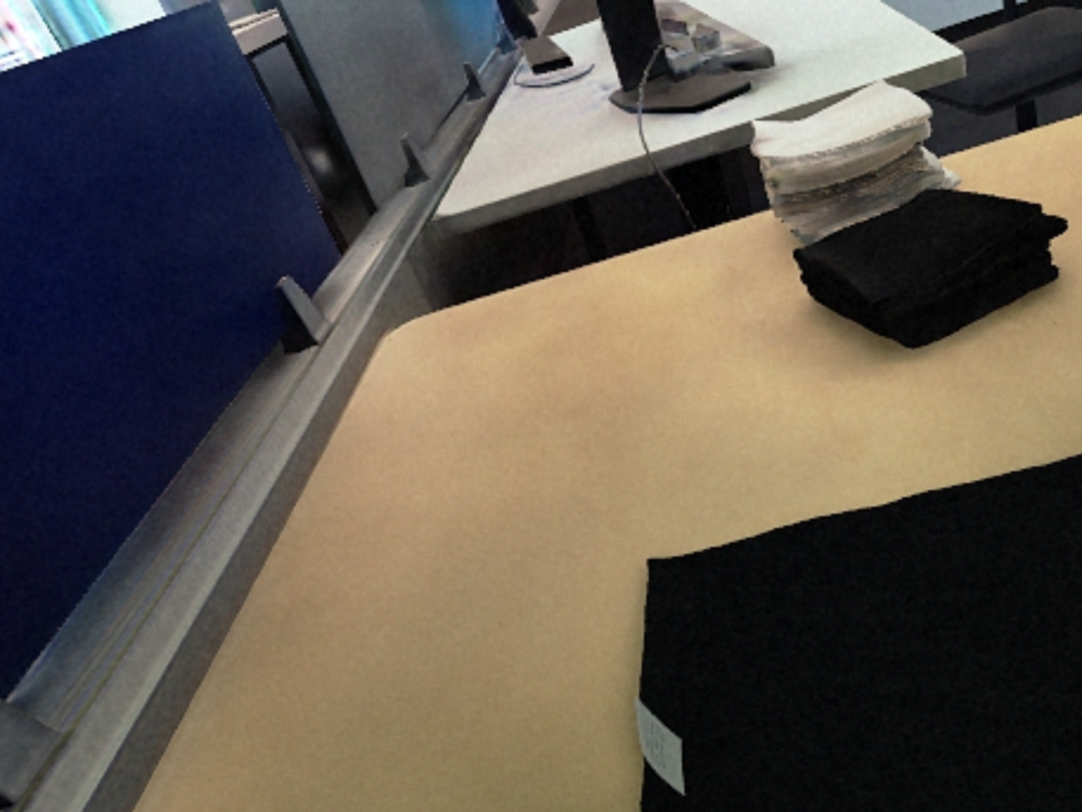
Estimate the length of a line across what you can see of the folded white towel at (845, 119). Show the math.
Physical span ≈ 17.1 cm
Edges: (750, 151), (915, 96)
Span in pixels = √((915 − 750)² + (151 − 96)²) = 174 px
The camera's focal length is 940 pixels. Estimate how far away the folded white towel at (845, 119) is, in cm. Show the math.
Distance = focal length × physical span / span in pixels = 940 × 17.1 / 174 = 92.4 cm
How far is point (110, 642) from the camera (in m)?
0.635
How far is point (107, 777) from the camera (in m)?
0.574
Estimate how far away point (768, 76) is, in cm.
143.3
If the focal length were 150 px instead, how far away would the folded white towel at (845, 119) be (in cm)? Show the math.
Distance = focal length × physical span / span in pixels = 150 × 17.1 / 174 = 14.7 cm
